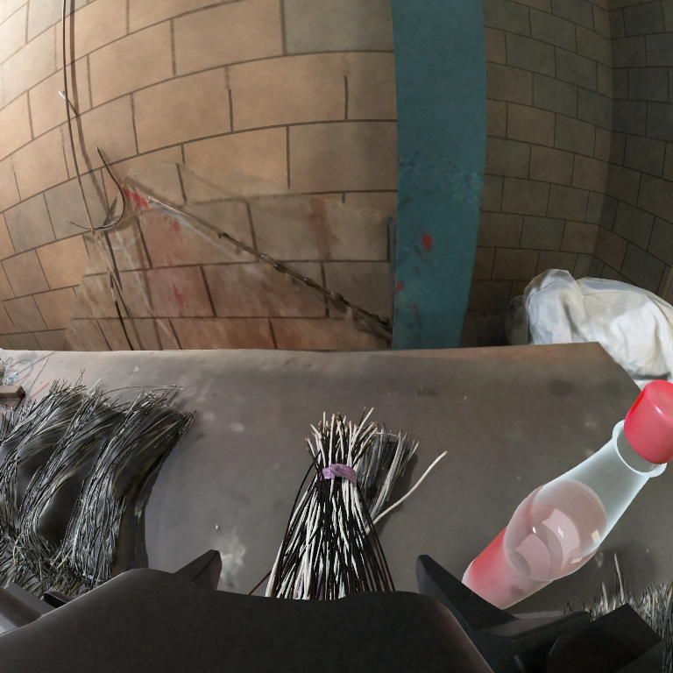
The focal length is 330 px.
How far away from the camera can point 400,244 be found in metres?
0.545

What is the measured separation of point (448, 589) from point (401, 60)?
58.1 cm

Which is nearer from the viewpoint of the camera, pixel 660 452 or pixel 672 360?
pixel 660 452

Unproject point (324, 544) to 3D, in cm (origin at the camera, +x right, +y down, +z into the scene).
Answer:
(-0.8, 14.3, 19.5)

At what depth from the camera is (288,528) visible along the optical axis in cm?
20.4

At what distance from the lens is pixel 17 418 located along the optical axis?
0.344 meters

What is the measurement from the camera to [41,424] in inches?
12.36

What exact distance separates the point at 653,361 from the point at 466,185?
53.0 centimetres

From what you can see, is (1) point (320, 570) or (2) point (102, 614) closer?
(2) point (102, 614)

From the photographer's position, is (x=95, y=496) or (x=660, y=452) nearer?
(x=660, y=452)

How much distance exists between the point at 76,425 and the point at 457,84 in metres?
0.737

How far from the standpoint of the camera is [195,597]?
25 millimetres

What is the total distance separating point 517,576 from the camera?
0.127m

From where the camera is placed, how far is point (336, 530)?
0.724ft

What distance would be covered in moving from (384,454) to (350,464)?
0.147 ft

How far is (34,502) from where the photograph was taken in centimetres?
20.4

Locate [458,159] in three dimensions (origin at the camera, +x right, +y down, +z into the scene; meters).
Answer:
(0.196, -0.283, 0.451)
